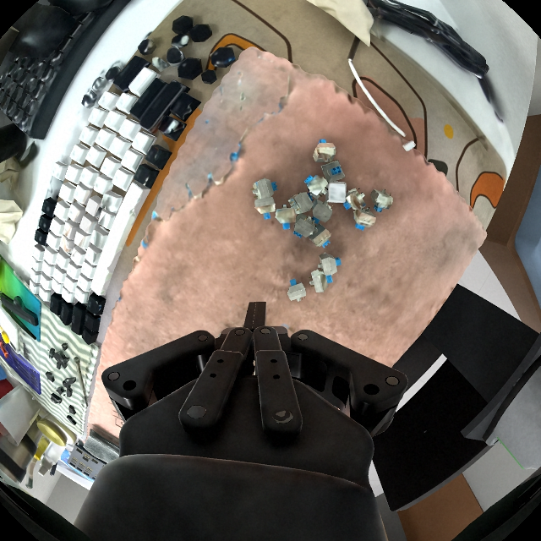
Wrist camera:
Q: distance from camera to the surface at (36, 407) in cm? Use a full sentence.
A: The camera is separated from the surface at (36, 407) by 25.6 centimeters.
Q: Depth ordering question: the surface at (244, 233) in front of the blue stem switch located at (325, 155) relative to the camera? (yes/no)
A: No
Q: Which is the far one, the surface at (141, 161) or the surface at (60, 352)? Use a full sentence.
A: Comparing the surface at (141, 161) with the surface at (60, 352), the object at greater depth is the surface at (60, 352).
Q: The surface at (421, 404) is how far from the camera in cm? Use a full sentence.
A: By my estimate, the surface at (421, 404) is 57.9 centimeters from the camera.
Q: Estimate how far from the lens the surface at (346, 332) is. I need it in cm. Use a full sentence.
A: From the viewpoint of this photo, the surface at (346, 332) is 21.7 centimeters away.
